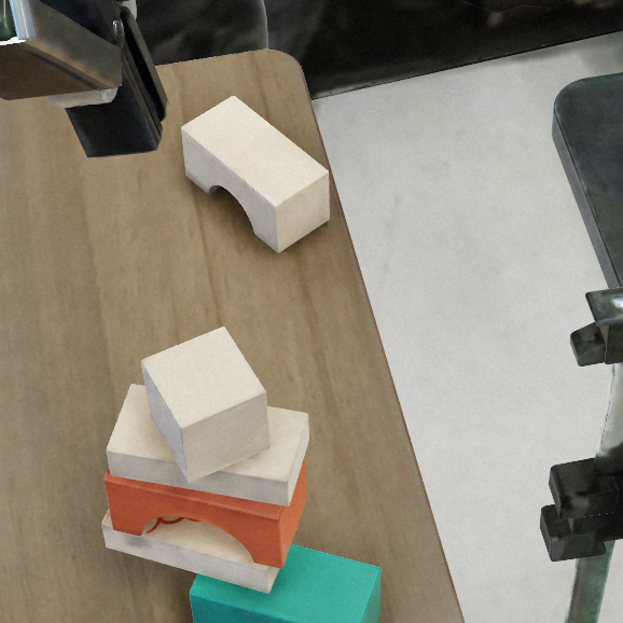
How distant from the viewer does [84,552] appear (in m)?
0.686

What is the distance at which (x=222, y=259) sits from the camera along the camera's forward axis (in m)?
0.776

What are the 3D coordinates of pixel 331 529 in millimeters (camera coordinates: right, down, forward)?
(7, 80, 689)

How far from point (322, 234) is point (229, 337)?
195mm

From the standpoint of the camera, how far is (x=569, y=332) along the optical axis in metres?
1.651

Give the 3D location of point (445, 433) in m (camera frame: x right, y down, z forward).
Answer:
(0.113, 0.103, 1.584)

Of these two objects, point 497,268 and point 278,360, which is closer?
point 278,360

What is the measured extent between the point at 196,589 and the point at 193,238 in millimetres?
190

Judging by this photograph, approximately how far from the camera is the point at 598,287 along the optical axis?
5.526ft

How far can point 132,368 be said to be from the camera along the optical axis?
0.740 meters

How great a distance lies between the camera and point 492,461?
61.58 inches

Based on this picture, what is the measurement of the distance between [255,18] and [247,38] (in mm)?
31

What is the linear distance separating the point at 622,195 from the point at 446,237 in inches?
38.06

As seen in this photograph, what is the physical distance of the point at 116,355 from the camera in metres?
0.745

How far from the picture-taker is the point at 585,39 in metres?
1.898

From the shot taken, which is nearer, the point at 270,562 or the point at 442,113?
the point at 270,562
